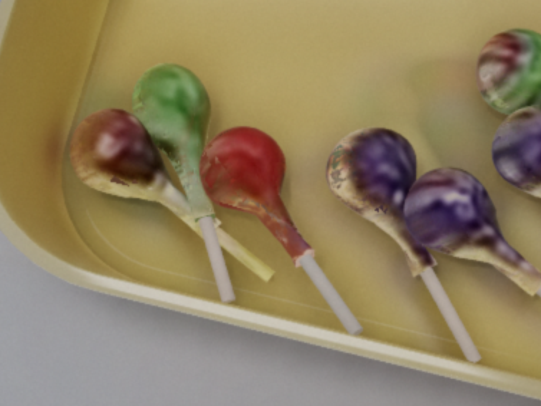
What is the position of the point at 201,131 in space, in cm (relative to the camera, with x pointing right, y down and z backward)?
(-2.2, -2.3, -46.6)

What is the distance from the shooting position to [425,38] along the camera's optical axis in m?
0.484

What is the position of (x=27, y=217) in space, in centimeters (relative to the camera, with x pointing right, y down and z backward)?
(-7.1, 0.4, -42.9)

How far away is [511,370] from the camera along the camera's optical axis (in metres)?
0.452

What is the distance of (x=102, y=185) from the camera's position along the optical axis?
46.1 cm

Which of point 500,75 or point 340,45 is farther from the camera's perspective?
point 340,45

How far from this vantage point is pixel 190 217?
0.464 meters

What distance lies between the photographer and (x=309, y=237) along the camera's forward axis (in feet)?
1.544

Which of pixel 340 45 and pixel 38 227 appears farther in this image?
pixel 340 45

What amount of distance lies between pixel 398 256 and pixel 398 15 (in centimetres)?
8.2

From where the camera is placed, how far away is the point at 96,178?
459mm

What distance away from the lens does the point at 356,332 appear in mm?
439

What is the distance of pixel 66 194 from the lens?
0.477 m

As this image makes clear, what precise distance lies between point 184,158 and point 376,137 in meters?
0.061

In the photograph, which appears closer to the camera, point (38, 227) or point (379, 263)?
point (38, 227)

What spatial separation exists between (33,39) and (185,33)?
64mm

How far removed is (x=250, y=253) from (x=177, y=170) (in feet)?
0.115
